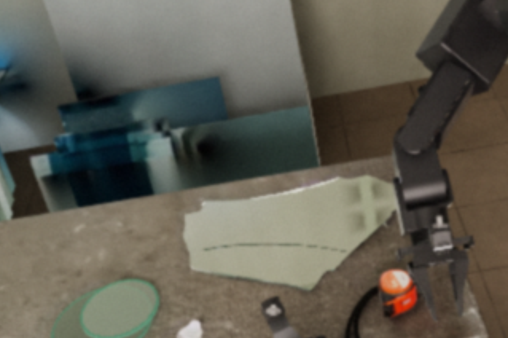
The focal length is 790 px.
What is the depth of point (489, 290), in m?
2.245
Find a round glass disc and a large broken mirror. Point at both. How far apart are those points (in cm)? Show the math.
Round glass disc: pixel (134, 313), depth ≈ 128.3 cm
Large broken mirror: pixel (289, 220), depth ≈ 142.2 cm
Gap across the image ≈ 28.3 cm
Depth gap = 142.2 - 128.3 = 13.9 cm
Total distance = √(gap across the image² + depth gap²) = √(28.3² + 13.9²) = 31.5 cm
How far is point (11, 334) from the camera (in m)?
1.301
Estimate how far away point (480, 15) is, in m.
1.127
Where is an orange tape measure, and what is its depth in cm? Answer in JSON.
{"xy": [400, 297], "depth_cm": 118.7}
